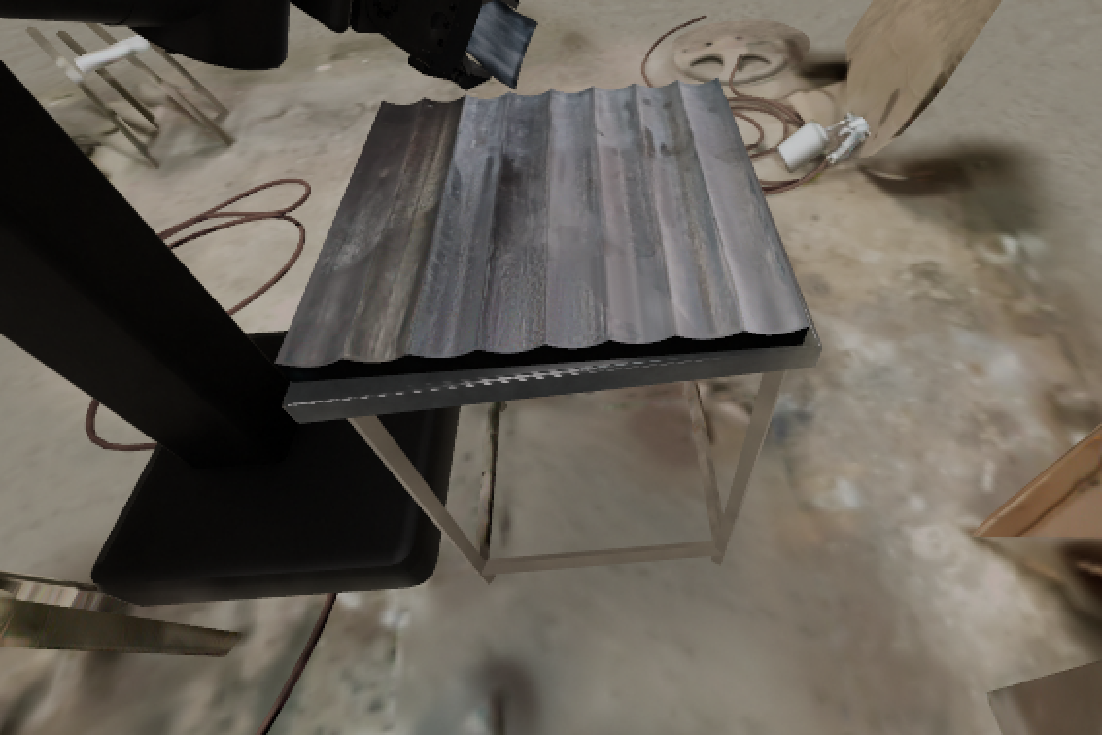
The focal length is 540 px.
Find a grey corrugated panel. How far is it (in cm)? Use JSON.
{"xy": [413, 253], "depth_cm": 58.2}
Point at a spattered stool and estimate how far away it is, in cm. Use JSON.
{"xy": [63, 611], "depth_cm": 76.9}
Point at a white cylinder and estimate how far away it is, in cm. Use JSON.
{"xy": [809, 133], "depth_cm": 174.8}
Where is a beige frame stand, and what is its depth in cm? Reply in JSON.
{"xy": [376, 434], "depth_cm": 62.9}
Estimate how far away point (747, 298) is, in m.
0.521
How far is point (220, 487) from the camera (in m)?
0.990
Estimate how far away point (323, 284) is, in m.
0.554
